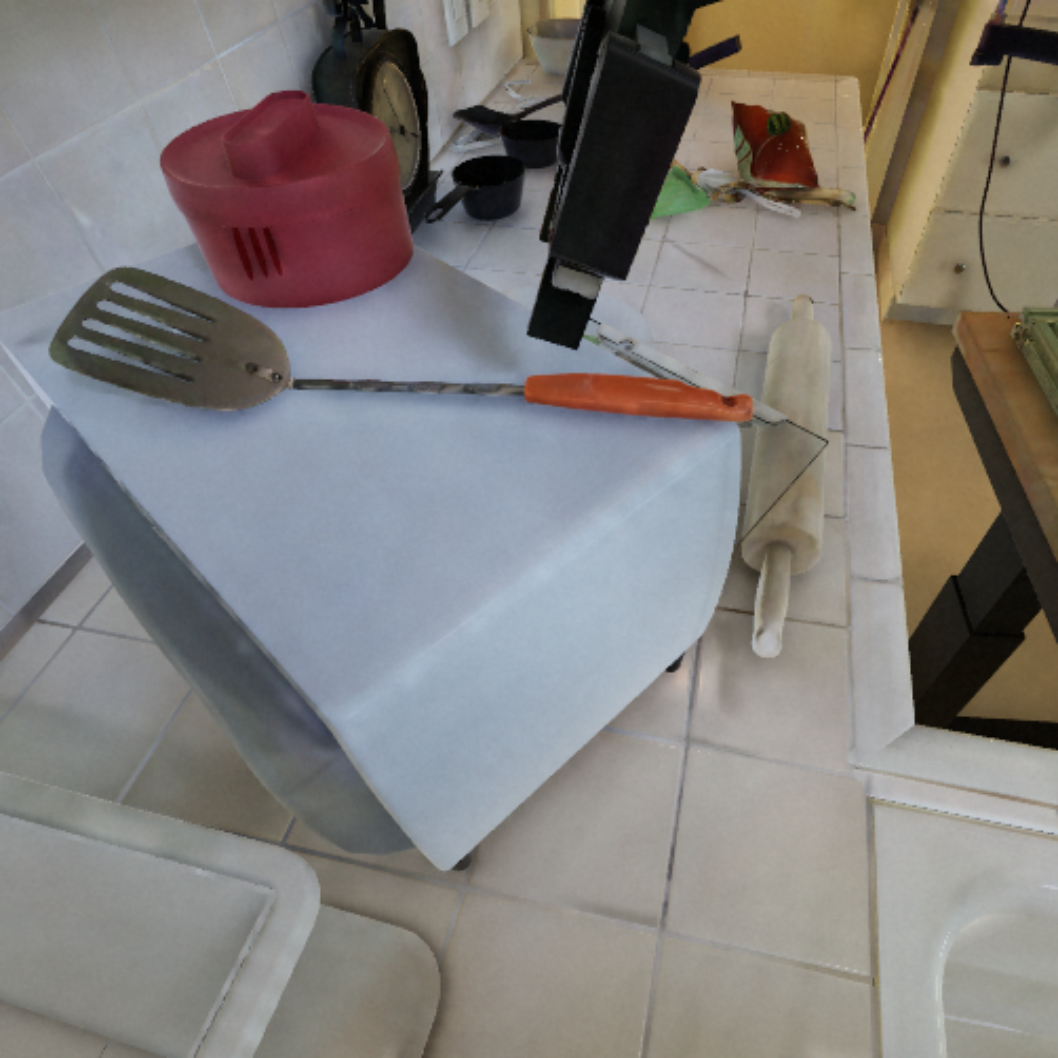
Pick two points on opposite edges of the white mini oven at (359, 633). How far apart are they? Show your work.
Real size ≈ 20.3 cm
Opposite edges: (321, 838), (404, 392)
Size in the image = √((404 - 321)² + (838 - 392)²) = 454 px
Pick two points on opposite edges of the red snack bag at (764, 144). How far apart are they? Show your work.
Real size ≈ 9.9 cm
Opposite edges: (733, 144), (808, 144)
Size in the image = 808 - 733 = 75 px
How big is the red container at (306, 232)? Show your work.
Real size ≈ 11.4 cm
Opposite edges: (198, 244), (398, 159)
Size in the image = √((398 - 198)² + (244 - 159)²) = 217 px
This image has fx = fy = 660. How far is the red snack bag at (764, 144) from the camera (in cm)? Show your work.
Distance = focal length · real size / size in the image = 660 · 9.9 / 75 = 87.1 cm
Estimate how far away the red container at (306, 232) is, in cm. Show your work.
Distance = focal length · real size / size in the image = 660 · 11.4 / 217 = 34.7 cm
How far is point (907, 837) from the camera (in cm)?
38.7
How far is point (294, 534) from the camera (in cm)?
26.2
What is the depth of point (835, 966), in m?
0.348
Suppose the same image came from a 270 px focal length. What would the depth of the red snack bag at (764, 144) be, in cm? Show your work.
Distance = focal length · real size / size in the image = 270 · 9.9 / 75 = 35.6 cm
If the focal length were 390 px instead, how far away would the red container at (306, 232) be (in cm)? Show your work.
Distance = focal length · real size / size in the image = 390 · 11.4 / 217 = 20.5 cm
